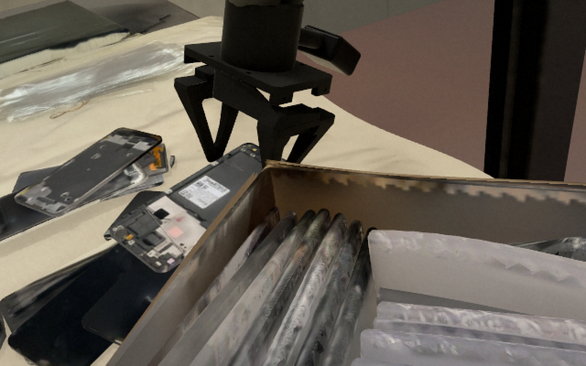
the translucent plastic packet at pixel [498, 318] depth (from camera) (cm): 22
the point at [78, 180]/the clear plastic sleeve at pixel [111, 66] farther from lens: clear plastic sleeve at pixel [111, 66]
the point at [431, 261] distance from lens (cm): 24
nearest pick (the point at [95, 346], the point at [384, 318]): point at [384, 318]
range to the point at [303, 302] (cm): 26
